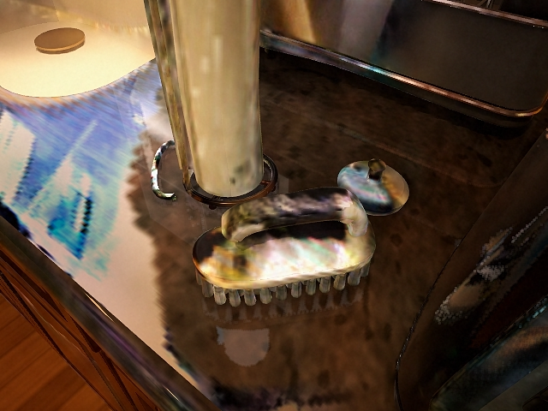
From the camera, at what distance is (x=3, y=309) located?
4.316 ft

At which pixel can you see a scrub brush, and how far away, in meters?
[247,242], 0.281 meters

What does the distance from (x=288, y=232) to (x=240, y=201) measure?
6.5 cm

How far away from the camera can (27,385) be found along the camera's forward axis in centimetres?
115.5

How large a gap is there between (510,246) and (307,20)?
0.353 m

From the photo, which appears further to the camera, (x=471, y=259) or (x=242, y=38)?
(x=242, y=38)

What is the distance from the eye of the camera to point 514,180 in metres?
0.191

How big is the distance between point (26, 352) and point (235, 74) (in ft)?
4.154

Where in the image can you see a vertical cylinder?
[167,75]

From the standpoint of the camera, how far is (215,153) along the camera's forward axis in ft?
1.007

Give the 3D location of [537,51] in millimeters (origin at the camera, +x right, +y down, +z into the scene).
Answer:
(198, -116, 327)

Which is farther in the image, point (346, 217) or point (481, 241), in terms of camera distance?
point (346, 217)

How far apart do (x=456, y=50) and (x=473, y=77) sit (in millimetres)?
27

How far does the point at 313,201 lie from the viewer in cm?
25.6

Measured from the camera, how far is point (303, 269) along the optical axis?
0.872 feet

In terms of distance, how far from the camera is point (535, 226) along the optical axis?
0.426 feet

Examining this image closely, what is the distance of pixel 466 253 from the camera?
0.195 meters

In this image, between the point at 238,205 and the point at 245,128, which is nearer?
the point at 238,205

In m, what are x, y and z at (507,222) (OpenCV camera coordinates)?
(0.083, 0.006, 0.154)
